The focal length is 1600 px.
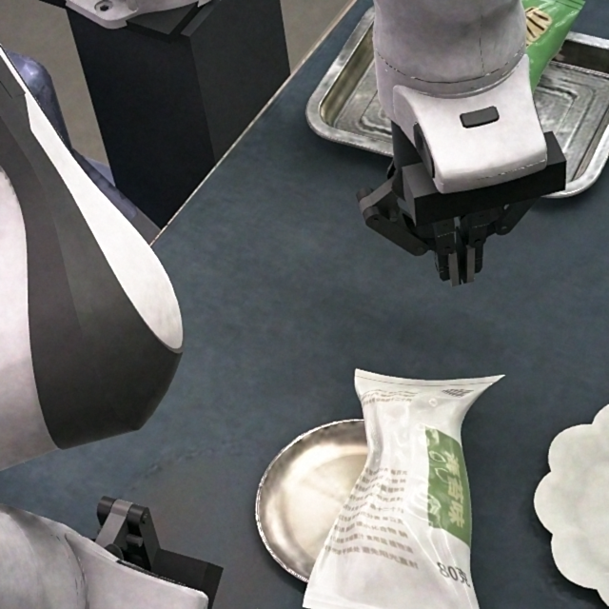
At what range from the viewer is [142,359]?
62.3cm

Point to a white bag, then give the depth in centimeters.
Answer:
[424, 521], 100.2 centimeters

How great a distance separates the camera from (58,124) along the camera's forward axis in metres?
1.397

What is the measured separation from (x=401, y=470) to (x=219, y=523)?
14.0cm

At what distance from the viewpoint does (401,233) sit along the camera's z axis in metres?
1.026

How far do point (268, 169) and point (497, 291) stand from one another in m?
0.223

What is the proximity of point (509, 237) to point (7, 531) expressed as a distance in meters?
0.663

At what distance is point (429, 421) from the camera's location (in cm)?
103.9

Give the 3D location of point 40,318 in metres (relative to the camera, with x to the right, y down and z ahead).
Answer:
(-0.100, 0.005, 0.606)

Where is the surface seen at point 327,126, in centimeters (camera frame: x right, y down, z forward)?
(1.9, -14.3, 128.2)

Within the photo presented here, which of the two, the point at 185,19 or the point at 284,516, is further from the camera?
the point at 185,19

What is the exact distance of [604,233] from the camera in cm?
121.0

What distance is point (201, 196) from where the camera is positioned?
1277 millimetres

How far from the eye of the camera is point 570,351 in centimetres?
114.4

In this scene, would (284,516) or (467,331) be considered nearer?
(284,516)

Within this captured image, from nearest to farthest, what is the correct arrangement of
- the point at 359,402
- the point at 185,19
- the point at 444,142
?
the point at 444,142
the point at 359,402
the point at 185,19

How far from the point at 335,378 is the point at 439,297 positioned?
0.104 m

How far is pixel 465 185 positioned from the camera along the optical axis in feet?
2.923
